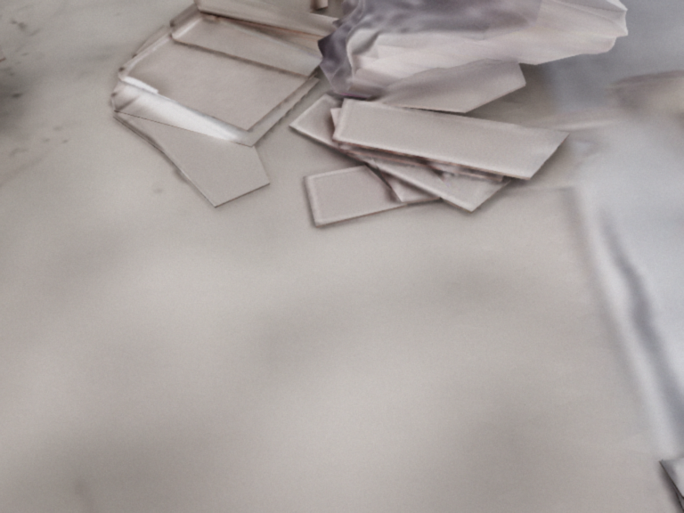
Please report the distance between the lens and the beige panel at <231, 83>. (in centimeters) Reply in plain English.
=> Roughly 60.4 centimetres from the viewpoint.
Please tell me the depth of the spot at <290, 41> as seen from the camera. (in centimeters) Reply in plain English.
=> It's 62.9 centimetres away.
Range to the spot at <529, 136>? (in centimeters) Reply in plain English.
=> Roughly 53.6 centimetres from the viewpoint.
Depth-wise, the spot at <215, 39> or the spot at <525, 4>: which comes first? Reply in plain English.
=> The spot at <525, 4>, by the look of it.
